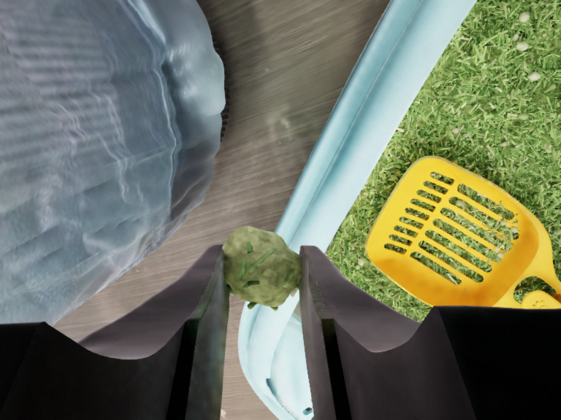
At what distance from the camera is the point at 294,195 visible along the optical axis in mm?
323

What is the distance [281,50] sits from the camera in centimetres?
39.6

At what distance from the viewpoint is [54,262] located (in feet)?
0.675

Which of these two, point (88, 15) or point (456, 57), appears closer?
point (88, 15)

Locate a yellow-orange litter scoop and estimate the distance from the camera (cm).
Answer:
[513, 263], 34.5 cm

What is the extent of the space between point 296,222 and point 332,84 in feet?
0.430

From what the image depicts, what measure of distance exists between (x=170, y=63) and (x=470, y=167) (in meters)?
0.224

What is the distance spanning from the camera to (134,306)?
0.551 m

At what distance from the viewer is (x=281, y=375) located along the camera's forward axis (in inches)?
14.35

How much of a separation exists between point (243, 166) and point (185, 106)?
15.7 centimetres

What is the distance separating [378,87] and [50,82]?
0.478 feet

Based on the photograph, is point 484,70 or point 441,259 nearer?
point 484,70

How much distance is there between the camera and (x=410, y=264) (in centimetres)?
37.9

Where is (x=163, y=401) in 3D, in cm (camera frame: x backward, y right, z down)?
(-6.9, -1.7, 2.8)

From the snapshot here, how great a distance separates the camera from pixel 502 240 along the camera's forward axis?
0.354 metres

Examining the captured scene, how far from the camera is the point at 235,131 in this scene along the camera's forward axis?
435mm

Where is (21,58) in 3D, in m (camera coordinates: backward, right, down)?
(-0.191, -0.105, -0.062)

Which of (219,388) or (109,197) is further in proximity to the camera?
(109,197)
